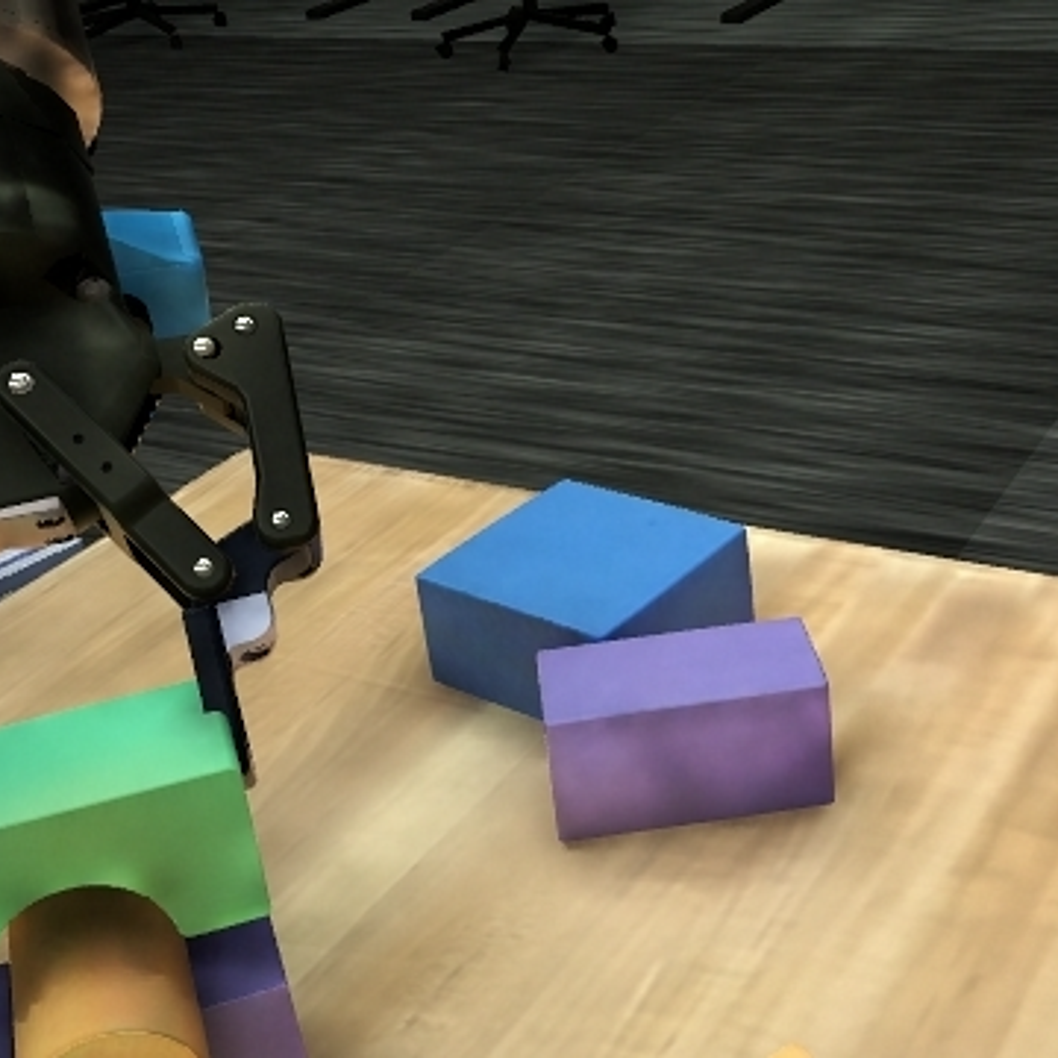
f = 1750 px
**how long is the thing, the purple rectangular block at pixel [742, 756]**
That's around 0.076 m.

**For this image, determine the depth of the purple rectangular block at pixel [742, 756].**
It's 0.466 m away.

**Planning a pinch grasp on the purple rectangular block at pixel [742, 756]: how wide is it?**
About 0.053 m, judging by the image.

